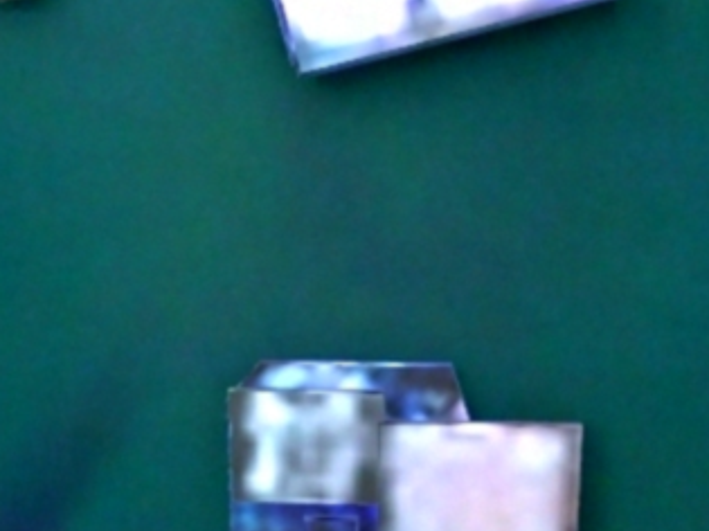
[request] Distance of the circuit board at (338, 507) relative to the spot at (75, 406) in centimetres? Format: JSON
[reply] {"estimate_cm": 2.5}
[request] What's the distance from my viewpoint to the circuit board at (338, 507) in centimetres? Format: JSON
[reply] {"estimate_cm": 11.0}
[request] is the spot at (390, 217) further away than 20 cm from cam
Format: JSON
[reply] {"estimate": false}
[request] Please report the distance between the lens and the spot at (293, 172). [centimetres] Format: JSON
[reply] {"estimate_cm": 10.7}
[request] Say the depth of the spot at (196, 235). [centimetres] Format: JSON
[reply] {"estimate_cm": 10.9}
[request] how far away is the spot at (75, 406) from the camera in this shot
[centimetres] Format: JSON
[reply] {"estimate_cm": 11.2}
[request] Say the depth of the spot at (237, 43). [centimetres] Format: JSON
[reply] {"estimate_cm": 10.6}
